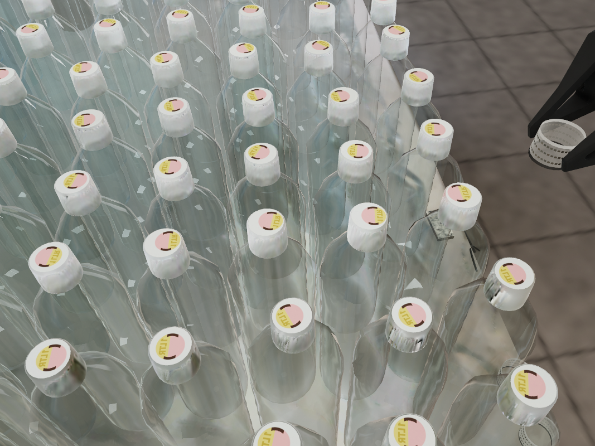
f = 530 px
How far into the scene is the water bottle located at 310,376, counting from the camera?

I'd estimate 35.6 cm.

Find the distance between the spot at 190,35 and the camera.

Estimated at 57.5 cm.

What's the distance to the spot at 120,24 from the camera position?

Somewhere near 56.5 cm.

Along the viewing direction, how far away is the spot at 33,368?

Its depth is about 32.1 cm.

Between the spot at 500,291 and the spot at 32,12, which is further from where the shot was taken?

It's the spot at 32,12.

